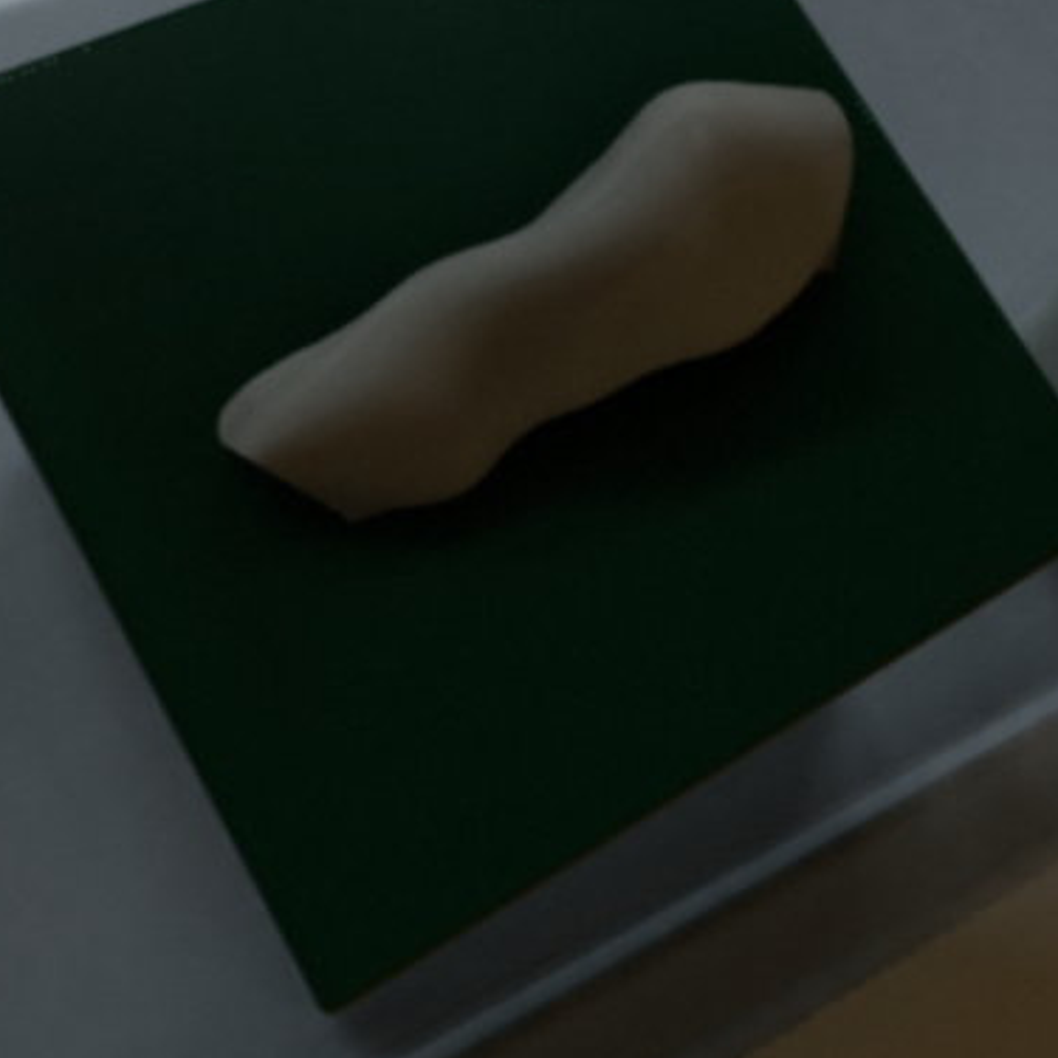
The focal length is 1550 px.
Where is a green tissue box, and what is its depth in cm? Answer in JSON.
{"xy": [399, 805], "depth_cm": 16.5}
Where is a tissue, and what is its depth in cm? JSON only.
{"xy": [517, 328], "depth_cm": 16.7}
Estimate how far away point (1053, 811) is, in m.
0.255
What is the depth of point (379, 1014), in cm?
26.7
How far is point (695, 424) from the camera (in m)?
0.188
